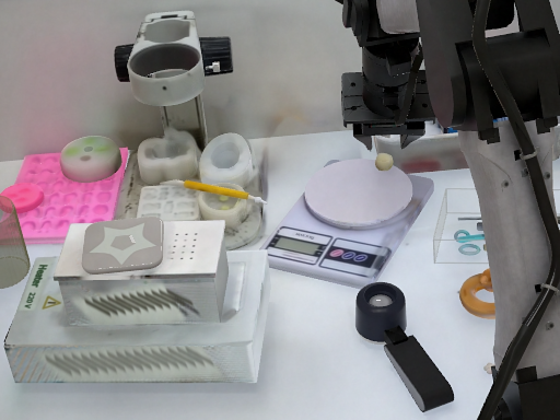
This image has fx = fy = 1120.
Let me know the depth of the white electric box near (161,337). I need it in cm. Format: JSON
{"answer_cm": 106.4}

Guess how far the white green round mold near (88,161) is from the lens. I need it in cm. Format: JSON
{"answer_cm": 137.5}

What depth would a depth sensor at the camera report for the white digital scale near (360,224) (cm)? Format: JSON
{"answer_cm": 126.1}

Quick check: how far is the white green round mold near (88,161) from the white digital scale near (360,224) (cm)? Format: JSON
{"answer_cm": 35.4}

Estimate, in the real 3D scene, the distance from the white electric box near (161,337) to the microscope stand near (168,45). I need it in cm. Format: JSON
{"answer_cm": 36.1}

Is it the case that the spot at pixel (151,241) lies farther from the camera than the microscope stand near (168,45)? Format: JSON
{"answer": false}

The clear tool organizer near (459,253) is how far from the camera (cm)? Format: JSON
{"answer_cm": 121.0}

